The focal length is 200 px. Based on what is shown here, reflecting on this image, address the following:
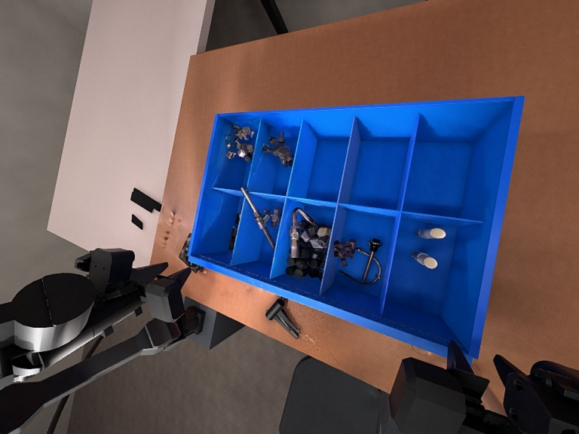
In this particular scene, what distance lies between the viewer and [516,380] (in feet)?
0.426

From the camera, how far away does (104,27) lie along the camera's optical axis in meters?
1.059

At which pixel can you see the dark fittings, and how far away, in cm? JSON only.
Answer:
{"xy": [347, 250], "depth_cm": 39.4}

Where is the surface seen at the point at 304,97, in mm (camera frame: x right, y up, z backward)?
(42, 324, -547)

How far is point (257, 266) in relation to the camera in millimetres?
493

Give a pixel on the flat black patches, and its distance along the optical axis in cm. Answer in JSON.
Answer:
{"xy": [142, 198], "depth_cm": 79.2}

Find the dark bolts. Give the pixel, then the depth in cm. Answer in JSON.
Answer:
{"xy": [280, 151], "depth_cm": 43.5}

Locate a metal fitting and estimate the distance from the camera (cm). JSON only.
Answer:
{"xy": [322, 235], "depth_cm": 40.2}

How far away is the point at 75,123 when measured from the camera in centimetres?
110.1

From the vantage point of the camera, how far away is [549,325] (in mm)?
331

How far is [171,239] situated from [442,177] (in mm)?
802

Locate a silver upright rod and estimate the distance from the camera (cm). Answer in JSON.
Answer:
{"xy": [432, 263], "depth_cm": 29.3}

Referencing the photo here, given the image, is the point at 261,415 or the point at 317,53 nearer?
the point at 317,53

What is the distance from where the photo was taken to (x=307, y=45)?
55.8cm

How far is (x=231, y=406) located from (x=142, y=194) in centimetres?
154.1

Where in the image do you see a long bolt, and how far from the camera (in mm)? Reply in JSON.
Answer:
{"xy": [374, 242], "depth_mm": 418}

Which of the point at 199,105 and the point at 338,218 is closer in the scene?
the point at 338,218

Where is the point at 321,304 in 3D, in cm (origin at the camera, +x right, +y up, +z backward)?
(5.4, -14.9, -34.3)

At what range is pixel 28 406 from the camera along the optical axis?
1.094ft

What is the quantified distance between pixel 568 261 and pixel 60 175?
1.925 meters

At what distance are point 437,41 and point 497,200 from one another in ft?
1.283

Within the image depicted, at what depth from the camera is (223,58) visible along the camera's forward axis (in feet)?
2.245

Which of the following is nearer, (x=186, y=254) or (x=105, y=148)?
(x=186, y=254)
